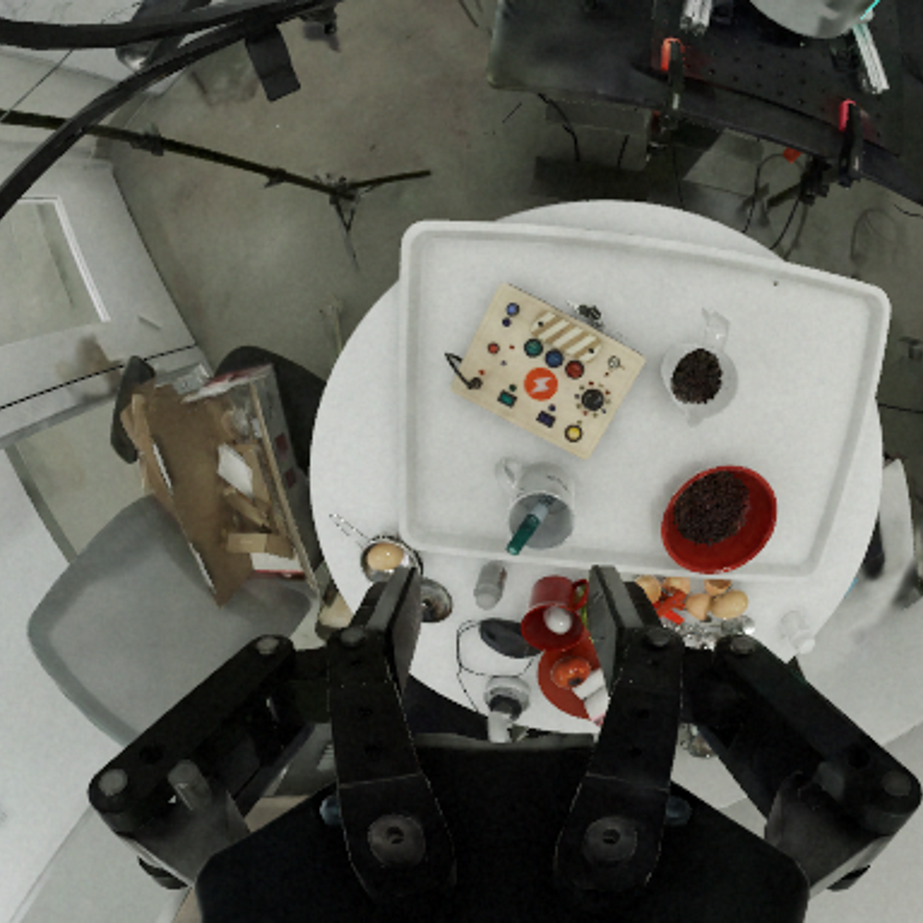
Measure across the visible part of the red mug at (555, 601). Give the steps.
True size ≈ 11.7 cm
Edges: (550, 651), (558, 574)
Apparent size = √((558 - 550)² + (651 - 574)²) = 77 px
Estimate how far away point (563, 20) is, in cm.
35.0
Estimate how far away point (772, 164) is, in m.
1.032
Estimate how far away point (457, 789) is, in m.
0.061
